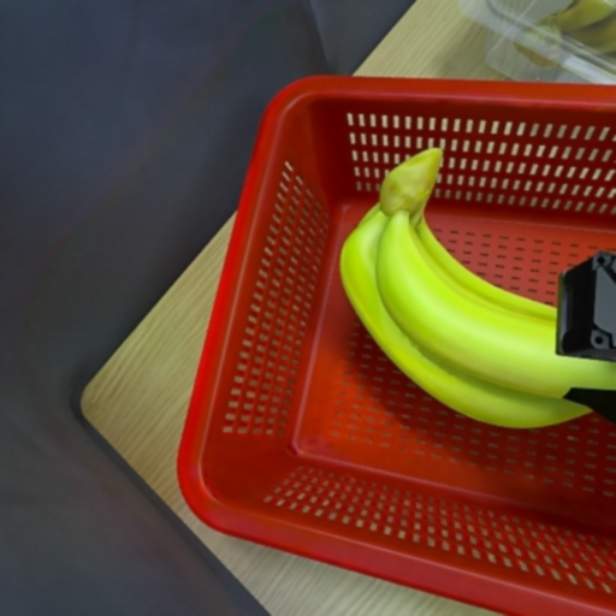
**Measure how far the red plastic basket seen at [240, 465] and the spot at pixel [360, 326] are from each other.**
~13.5cm.

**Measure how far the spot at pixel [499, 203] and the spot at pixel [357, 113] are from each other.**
~12.7cm.

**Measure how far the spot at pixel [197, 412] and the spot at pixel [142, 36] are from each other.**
~21.0cm.

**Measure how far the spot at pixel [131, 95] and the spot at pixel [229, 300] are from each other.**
~13.4cm.

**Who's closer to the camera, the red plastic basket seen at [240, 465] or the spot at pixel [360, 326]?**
The red plastic basket seen at [240, 465].

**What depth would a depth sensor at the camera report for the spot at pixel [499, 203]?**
~36.6cm.

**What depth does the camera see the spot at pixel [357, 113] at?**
~31.5cm.

